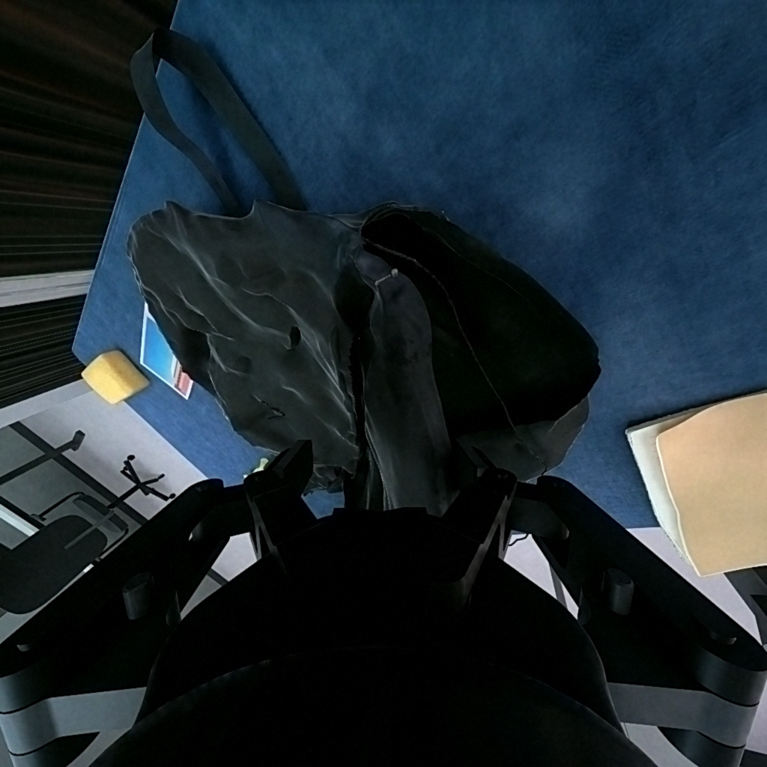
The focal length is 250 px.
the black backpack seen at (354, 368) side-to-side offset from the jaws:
Left 0.7in
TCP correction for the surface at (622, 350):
Right 7.4in, then up 2.3in
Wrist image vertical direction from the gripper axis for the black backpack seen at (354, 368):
Up
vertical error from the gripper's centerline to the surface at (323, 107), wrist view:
Up 8.9in
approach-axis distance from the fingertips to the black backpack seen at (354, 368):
1.1in
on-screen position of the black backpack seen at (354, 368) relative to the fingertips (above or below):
Above
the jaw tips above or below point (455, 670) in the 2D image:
Above
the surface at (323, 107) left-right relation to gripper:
Left
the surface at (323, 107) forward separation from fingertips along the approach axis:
2.4in
